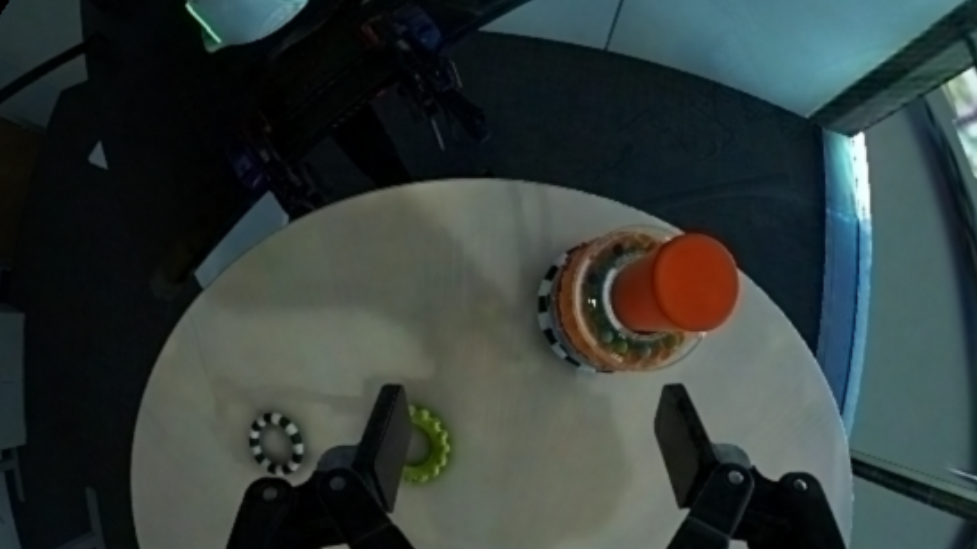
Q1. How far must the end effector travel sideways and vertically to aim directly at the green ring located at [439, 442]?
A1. left by 7.1cm, down by 16.0cm

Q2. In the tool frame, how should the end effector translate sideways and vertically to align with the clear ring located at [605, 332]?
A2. right by 4.0cm, down by 2.1cm

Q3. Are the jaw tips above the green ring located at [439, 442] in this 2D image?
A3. yes

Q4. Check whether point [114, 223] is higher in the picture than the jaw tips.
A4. yes

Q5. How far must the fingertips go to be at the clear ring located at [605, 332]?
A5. approx. 8.1cm

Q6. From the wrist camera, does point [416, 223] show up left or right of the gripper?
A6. left

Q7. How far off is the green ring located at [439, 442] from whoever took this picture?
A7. approx. 33.3cm

